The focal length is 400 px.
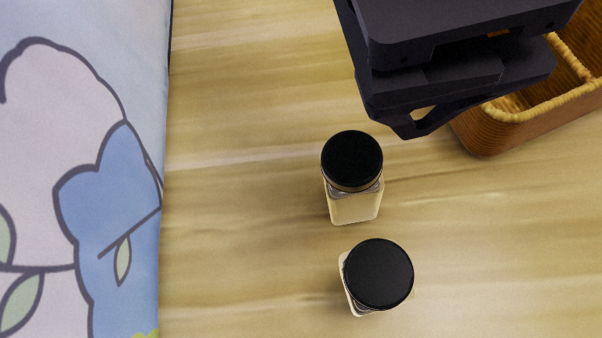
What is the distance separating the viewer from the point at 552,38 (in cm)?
31.8

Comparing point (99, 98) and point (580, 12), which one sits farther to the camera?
point (580, 12)

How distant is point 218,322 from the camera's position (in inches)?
13.55

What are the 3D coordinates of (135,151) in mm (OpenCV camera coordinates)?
(-147, -16, 356)

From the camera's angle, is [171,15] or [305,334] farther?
[171,15]

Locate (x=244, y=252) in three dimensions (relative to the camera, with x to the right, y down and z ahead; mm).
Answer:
(-52, 76, 364)

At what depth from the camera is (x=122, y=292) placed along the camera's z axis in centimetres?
31.1

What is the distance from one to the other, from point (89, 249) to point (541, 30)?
0.293 metres

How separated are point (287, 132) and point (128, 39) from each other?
17.4 centimetres

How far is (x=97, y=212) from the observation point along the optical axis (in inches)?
11.70

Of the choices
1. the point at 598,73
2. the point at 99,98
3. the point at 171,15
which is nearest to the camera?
the point at 99,98

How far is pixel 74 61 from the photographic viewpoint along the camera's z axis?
0.298 meters

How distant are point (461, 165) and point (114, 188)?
0.303 meters

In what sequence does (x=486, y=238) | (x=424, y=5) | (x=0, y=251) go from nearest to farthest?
(x=424, y=5) < (x=0, y=251) < (x=486, y=238)

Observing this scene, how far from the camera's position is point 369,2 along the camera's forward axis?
0.120 m

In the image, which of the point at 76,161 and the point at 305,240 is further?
the point at 305,240

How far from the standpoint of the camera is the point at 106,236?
0.999ft

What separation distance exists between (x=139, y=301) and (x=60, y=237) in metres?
0.099

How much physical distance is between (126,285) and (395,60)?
28.6 centimetres

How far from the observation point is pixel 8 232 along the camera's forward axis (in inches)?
8.73

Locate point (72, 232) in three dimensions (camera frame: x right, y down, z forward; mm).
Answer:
(-154, 43, 270)

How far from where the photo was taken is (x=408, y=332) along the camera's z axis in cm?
32.5

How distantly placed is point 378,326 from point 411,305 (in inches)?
1.26
